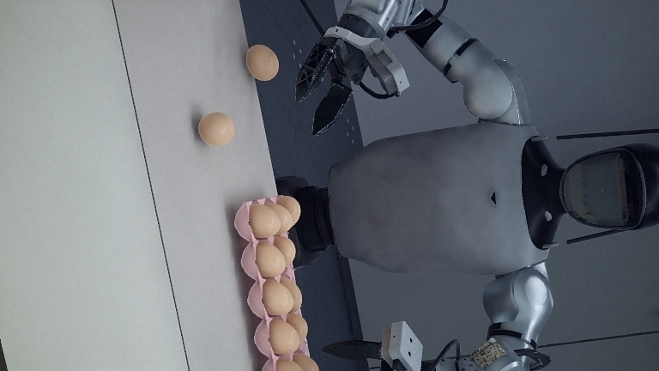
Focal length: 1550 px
| depth at the loose brown egg at pixel (x=264, y=68) | 6.4 ft. |
| the spot at pixel (x=81, y=274) compared to the spot at pixel (x=432, y=247), nearer | The spot at pixel (x=81, y=274). |
| estimated depth of the spot at pixel (x=10, y=165) | 4.5 ft. |
